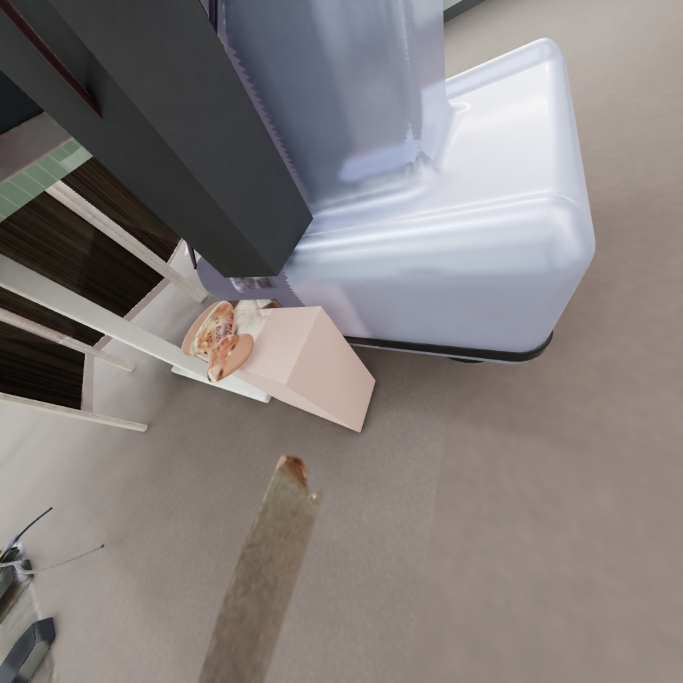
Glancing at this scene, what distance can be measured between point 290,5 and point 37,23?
231 millimetres

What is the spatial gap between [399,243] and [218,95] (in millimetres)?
263

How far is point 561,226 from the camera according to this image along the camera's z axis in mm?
225

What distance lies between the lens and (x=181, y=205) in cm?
29.7

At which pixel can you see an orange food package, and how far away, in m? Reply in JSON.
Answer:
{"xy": [200, 340], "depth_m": 0.431}

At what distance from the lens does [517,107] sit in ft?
1.24

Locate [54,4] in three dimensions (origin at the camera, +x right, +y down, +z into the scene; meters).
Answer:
(-0.202, -0.237, 0.162)

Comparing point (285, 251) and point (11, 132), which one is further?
point (11, 132)

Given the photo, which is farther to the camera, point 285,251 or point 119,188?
point 119,188

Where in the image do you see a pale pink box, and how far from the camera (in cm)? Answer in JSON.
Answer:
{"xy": [295, 371], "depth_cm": 34.6}

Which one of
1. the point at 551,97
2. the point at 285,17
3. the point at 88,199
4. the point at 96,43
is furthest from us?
the point at 88,199

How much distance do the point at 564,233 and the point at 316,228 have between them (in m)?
0.35

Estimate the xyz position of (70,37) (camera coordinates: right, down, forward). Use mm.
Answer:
(-206, -230, 175)

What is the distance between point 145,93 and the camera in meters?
0.21

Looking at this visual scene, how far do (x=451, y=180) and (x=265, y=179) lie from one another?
273 millimetres

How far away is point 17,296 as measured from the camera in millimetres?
884

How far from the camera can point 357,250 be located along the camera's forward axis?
0.33 metres

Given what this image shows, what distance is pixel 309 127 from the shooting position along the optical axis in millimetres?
348

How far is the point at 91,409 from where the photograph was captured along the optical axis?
0.80 m
